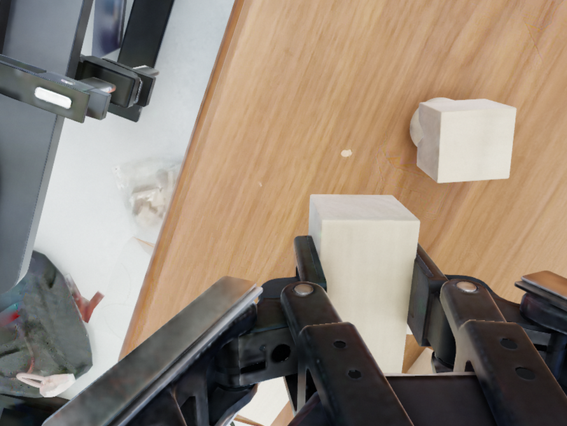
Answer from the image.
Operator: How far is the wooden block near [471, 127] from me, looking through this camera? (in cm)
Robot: 19.3 centimeters
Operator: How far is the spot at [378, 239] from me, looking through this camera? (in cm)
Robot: 14.3 centimeters
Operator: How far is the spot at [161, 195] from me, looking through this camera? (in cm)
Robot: 99.4 centimeters
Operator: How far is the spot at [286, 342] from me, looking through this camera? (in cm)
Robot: 11.9 centimeters
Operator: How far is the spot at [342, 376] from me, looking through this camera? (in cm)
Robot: 8.5 centimeters
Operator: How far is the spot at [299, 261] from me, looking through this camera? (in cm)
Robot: 14.6 centimeters
